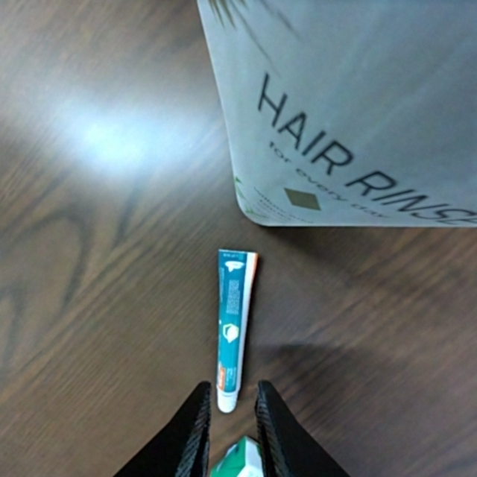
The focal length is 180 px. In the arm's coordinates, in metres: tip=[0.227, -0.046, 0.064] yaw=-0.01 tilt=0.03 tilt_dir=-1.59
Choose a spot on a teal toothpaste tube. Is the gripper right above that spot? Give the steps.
Teal toothpaste tube: pixel (232, 274)
Where the gripper would land: (236, 324)
Offset right in the image: about -0.003 m
Offset up in the image: about 0.041 m
Image right, in the arm's axes = (cos(yaw), sin(yaw)) = (cos(-0.01), sin(-0.01)) = (1.000, -0.010)
Image up, in the arm's axes = (-sin(yaw), cos(yaw)) = (0.010, 1.000)
Move = offset right * image right + offset up * image up = -0.003 * (1.000, -0.010) + 0.041 * (0.010, 1.000) = (-0.003, 0.041) m
New position = tip + move = (0.227, -0.046) + (-0.003, 0.041) = (0.224, -0.005) m
Length of the move = sqrt((-0.003)^2 + 0.041^2) = 0.041 m
Lined up (within 0.02 m)? 0.041 >= 0.02, so no
